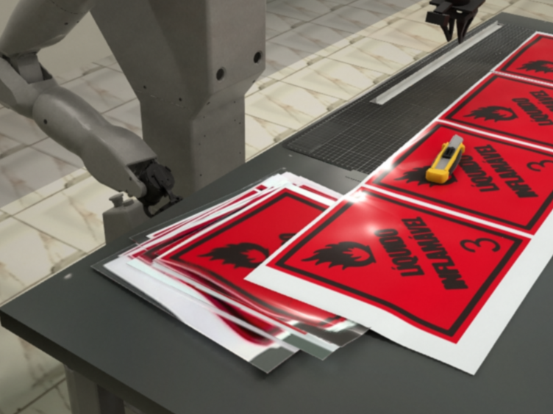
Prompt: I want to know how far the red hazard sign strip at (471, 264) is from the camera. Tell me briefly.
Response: 4.0 ft or so.

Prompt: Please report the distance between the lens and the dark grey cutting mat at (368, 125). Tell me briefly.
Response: Looks like 5.4 ft.

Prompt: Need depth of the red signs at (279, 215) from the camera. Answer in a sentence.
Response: It's about 4.4 ft away.

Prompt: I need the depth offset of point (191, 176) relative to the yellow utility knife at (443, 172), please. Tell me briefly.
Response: 1.4 ft more distance.

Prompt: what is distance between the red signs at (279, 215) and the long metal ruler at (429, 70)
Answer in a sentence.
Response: The distance is about 2.3 ft.

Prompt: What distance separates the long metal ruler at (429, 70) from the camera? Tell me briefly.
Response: Somewhere near 6.1 ft.

